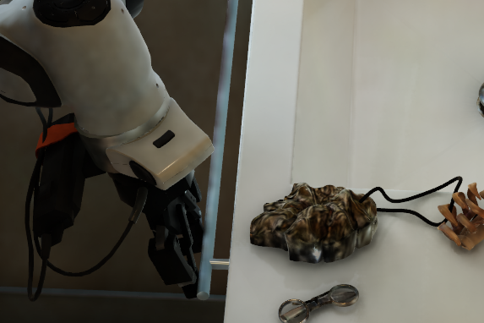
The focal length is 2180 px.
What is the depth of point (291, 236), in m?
1.926
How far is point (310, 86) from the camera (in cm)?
216.9
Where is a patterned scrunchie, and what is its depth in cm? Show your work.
Location: (333, 215)
Edge pixels: (257, 215), (375, 231)
Apparent size = sqrt((375 - 257)^2 + (231 - 215)^2) = 119 px
Physical size: about 10.7 cm
Depth = focal length * physical size / apparent size = 2180 * 10.7 / 119 = 196.0 cm
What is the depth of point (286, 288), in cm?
192.6
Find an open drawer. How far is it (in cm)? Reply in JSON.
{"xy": [209, 243], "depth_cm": 212.7}
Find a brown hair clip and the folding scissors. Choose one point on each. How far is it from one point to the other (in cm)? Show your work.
Brown hair clip: pixel (459, 221), depth: about 195.4 cm
Folding scissors: pixel (302, 310), depth: about 189.7 cm
Offset across the image: about 16.0 cm
Depth offset = 195.4 - 189.7 = 5.7 cm
Straight-line distance = sqrt(offset across the image^2 + depth offset^2) = sqrt(16.0^2 + 5.7^2) = 17.0 cm
